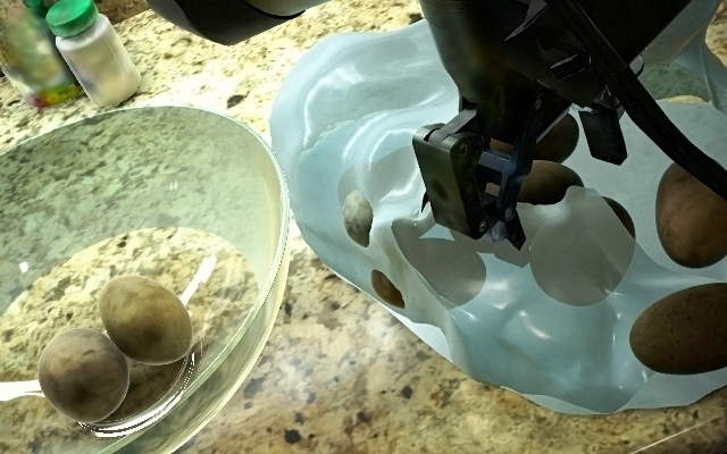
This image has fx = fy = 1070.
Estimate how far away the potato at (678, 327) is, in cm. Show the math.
True span ≈ 4.3 cm
Edge pixels: (678, 290), (678, 374)
Span in the image = 374 - 290 = 84 px
Distance from the camera = focal length * true span / span in the image = 1070 * 4.3 / 84 = 54.8 cm
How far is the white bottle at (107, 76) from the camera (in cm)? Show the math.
True span ≈ 7.0 cm
Edge pixels: (81, 31), (122, 101)
Span in the image = sqrt((122 - 81)^2 + (101 - 31)^2) = 81 px
Distance from the camera = focal length * true span / span in the image = 1070 * 7.0 / 81 = 92.5 cm
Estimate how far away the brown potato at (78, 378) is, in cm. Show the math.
True span ≈ 5.1 cm
Edge pixels: (52, 405), (114, 343)
Span in the image = sqrt((114 - 52)^2 + (405 - 343)^2) = 88 px
Distance from the camera = focal length * true span / span in the image = 1070 * 5.1 / 88 = 62.0 cm
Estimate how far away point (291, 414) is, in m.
0.625
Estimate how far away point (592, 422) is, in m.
0.561
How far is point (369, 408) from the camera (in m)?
0.611
